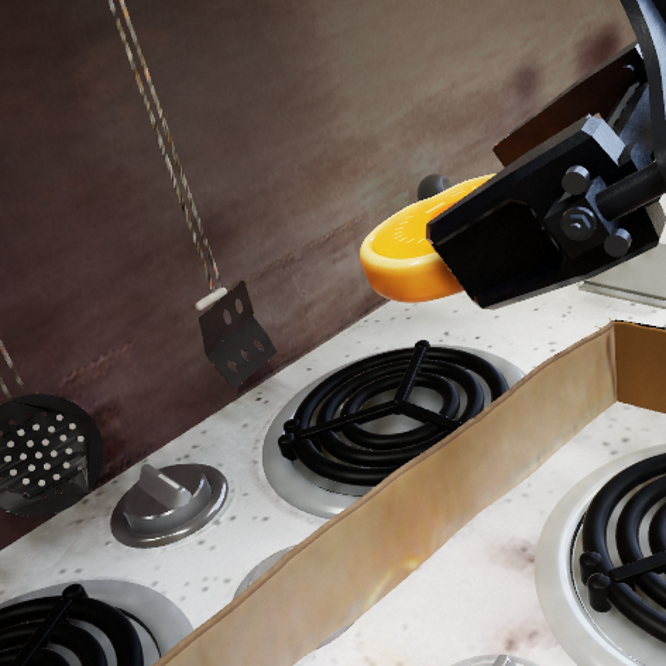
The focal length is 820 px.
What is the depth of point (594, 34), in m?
0.613
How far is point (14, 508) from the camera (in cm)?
31.6
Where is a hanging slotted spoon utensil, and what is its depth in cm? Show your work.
Position in the image: (55, 446)
Edge pixels: (37, 394), (37, 516)
Size in pixels = 516 - 394 = 122 px
Actual size: about 4.8 cm
Distance = focal length * actual size / size in pixels = 820 * 4.8 / 122 = 32.3 cm
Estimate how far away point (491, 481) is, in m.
0.336
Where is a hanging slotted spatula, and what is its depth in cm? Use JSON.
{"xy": [220, 342], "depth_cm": 38.3}
